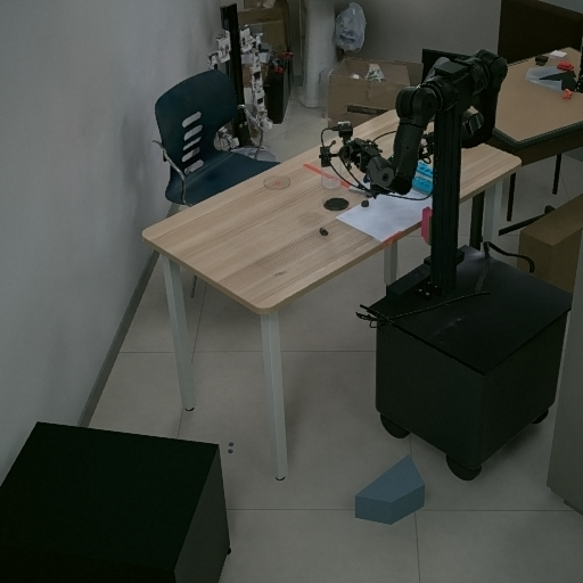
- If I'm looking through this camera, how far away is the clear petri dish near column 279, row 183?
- 11.6 ft
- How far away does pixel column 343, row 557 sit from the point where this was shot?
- 10.5 ft
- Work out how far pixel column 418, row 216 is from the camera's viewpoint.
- 10.9 ft
